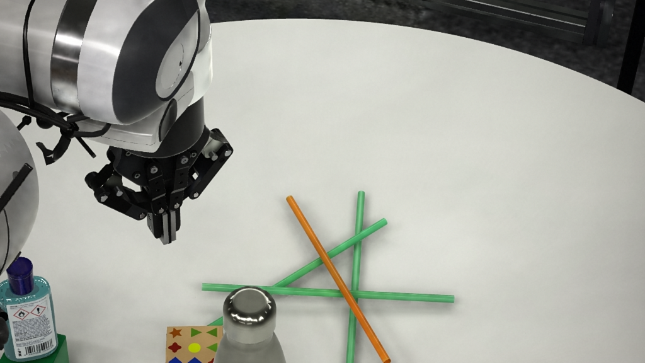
Input: What's the z-distance of the green stick located at (310, 290) from the camera? Answer in a sentence.
Output: It's roughly 1.57 m from the lens.
Input: For this image, determine the depth of the orange stick located at (353, 303). Tell me briefly.
Output: Approximately 1.55 m.
Input: Determine the distance from the green stick located at (310, 290) to the spot at pixel (438, 172). Tell me briefly.
Output: Roughly 0.24 m in a straight line.
Input: Is it more than 0.67 m from the camera to the spot at pixel (182, 274)? (Y/N)
Output: Y
Input: what is distance of the spot at pixel (639, 261) to the camera
Answer in a sentence.
Output: That's 1.64 m.
Input: Taking depth into account, what's the distance between the orange stick located at (353, 303) and the spot at pixel (244, 162)? Answer in a sentence.
Output: The distance is about 0.25 m.
Input: depth of the spot at pixel (244, 162) relative to the spot at pixel (176, 355), how much more
Answer in a sentence.
Output: The gap is 0.26 m.
